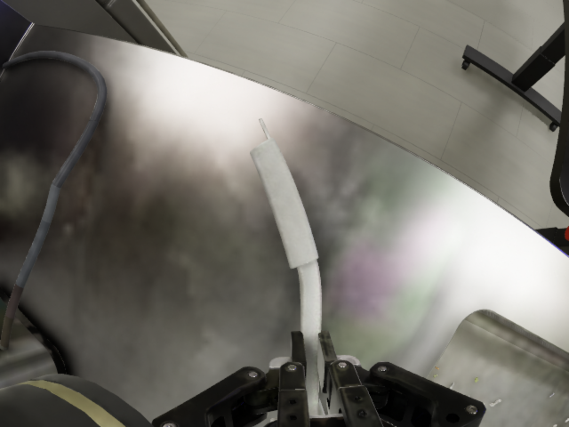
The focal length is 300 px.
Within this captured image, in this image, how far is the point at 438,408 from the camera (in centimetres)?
8.6

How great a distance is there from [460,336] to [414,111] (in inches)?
38.77

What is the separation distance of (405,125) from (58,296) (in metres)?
1.187

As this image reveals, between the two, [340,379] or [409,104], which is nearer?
[340,379]

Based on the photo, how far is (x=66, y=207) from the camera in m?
0.251

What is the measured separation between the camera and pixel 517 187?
3.215 ft

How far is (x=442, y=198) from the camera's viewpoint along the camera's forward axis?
0.202 m

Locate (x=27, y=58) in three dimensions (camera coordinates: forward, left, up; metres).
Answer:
(0.289, 0.400, 0.241)

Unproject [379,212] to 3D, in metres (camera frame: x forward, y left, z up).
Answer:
(0.208, -0.069, 0.001)

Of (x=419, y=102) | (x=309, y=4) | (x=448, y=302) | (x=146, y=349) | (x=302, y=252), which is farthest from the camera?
(x=309, y=4)

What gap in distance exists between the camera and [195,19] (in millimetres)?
1274

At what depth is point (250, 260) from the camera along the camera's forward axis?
0.218 meters

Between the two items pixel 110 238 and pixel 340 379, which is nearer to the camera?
pixel 340 379

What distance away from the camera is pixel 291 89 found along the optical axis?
1.155 meters

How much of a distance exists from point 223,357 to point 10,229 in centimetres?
32.5

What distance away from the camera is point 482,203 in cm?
19.6

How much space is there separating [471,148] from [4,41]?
1456mm

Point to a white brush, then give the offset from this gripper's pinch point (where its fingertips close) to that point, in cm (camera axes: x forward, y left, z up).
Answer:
(306, 248), offset (-0.4, 0.3, 6.1)
